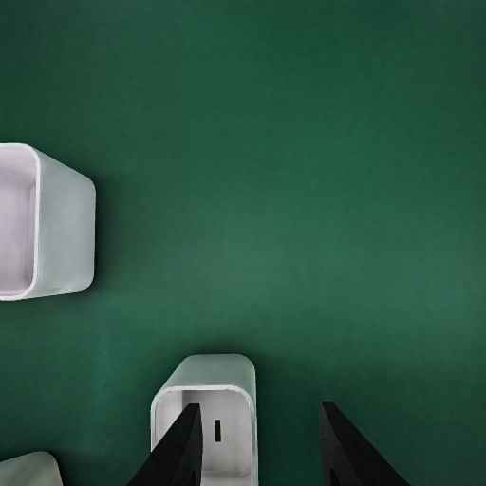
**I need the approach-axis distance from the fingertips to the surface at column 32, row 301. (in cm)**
Around 5.7 cm forward.

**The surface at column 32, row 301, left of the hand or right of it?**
The answer is left.

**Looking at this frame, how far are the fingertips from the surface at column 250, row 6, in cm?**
Close to 15.3 cm.

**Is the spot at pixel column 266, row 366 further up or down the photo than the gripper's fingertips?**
The spot at pixel column 266, row 366 is further up in the photo.

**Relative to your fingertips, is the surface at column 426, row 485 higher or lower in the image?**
The surface at column 426, row 485 is lower in the image.

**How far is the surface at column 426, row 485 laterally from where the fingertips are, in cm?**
Approximately 6.3 cm to the right.

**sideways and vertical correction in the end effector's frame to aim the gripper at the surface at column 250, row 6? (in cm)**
You'd move 0.2 cm to the left and 10.9 cm up.

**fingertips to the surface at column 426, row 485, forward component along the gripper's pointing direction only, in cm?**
2.4 cm from the fingertips.

